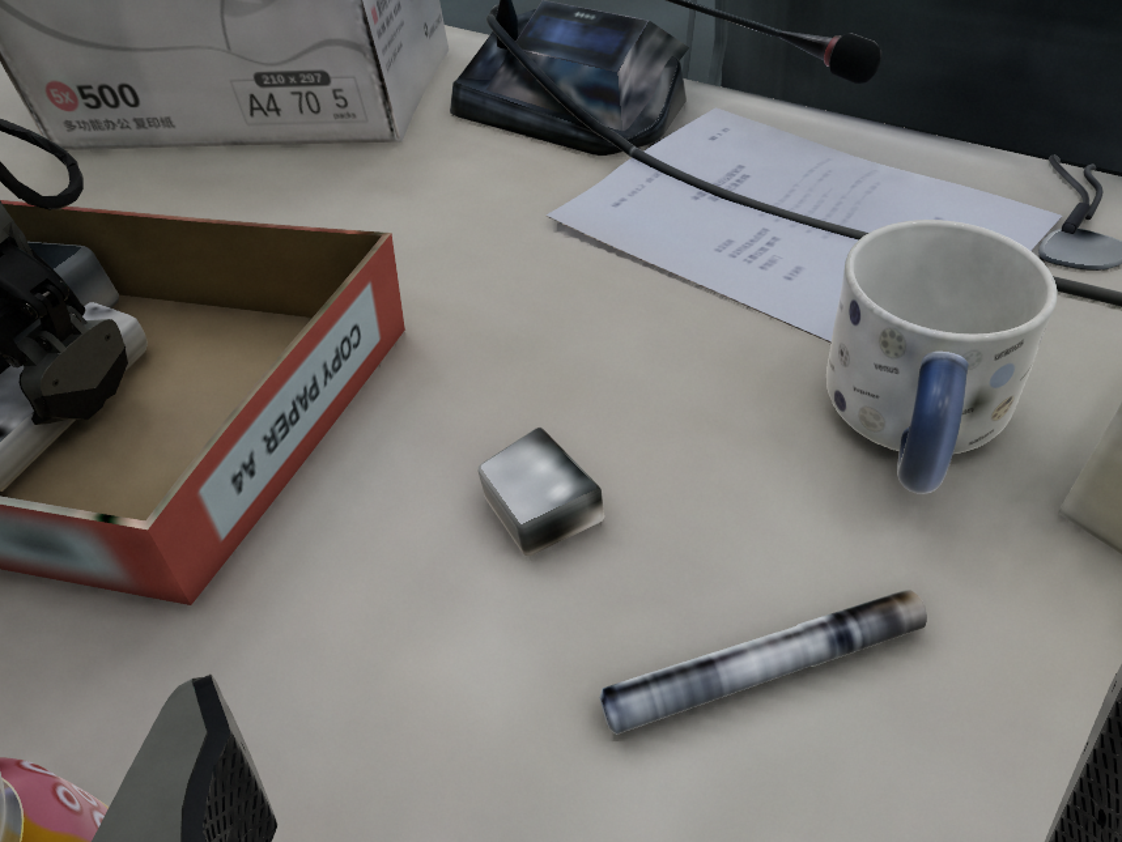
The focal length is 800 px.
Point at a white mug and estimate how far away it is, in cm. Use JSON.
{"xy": [896, 354], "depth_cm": 37.4}
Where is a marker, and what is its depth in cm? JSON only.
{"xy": [828, 638], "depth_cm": 33.2}
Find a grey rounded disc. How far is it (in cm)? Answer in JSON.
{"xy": [1092, 246], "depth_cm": 53.7}
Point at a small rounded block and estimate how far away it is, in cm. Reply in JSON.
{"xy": [545, 501], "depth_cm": 38.2}
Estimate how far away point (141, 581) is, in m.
0.373
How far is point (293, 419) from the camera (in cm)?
41.9
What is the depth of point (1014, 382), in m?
0.381
